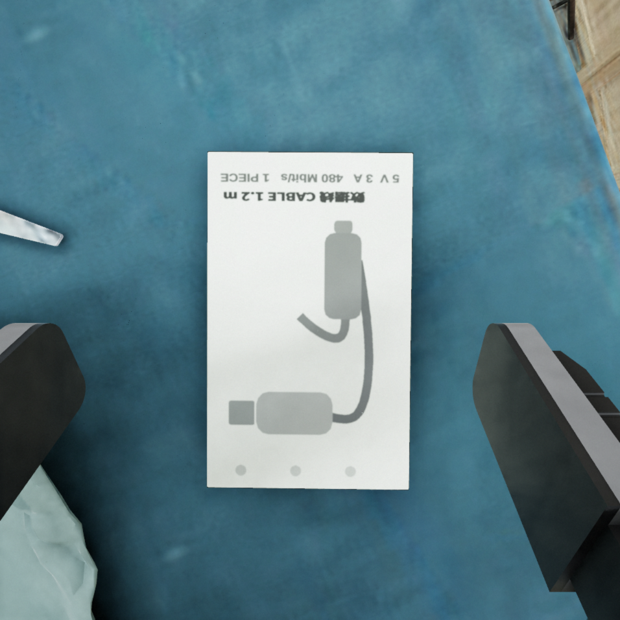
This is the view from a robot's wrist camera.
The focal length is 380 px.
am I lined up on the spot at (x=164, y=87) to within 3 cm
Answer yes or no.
No
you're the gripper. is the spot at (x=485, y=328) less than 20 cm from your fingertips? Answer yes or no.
Yes
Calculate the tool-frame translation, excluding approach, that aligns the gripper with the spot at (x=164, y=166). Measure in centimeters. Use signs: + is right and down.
(-5.5, -1.6)
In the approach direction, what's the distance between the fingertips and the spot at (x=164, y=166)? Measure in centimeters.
8.8
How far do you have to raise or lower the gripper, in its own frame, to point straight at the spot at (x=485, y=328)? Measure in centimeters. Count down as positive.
3.9
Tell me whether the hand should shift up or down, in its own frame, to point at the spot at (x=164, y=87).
up
